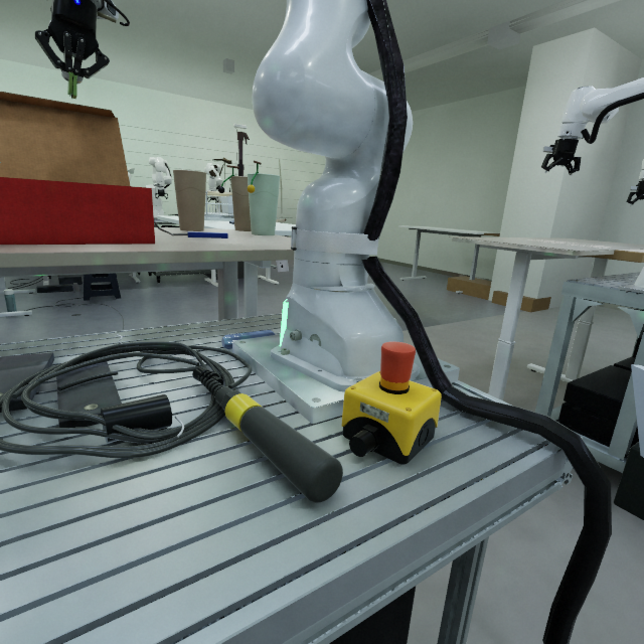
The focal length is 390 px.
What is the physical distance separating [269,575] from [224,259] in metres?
0.532

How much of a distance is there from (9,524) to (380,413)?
301mm

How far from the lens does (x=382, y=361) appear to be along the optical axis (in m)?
0.387

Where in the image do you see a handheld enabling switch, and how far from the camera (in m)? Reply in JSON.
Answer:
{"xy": [325, 473], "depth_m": 0.306}

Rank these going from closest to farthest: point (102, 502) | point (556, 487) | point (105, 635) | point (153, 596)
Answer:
point (105, 635) < point (153, 596) < point (102, 502) < point (556, 487)

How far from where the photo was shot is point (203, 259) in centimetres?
66.7

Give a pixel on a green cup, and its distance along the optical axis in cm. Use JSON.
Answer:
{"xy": [258, 212], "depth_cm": 104.2}

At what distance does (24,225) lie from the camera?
59.7cm

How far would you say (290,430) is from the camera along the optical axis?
352 millimetres

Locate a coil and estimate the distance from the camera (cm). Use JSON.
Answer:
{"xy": [132, 428], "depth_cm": 37.2}

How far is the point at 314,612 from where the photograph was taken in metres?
0.251

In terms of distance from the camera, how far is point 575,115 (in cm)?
152.6

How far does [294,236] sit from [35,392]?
37.2cm

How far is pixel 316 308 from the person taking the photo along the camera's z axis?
0.518 metres

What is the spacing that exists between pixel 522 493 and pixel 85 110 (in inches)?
39.06

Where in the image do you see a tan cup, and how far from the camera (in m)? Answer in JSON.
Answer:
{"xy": [194, 191], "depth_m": 1.051}

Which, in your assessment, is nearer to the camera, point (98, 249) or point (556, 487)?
point (556, 487)

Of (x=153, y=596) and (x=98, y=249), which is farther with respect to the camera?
(x=98, y=249)

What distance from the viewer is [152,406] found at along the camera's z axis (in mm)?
386

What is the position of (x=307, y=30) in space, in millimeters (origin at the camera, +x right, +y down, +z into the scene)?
(-16, -318, 426)

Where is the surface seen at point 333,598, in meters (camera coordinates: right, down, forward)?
(0.008, 0.183, 0.259)

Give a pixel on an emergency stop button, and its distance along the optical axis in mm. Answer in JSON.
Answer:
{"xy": [385, 403], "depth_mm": 372}
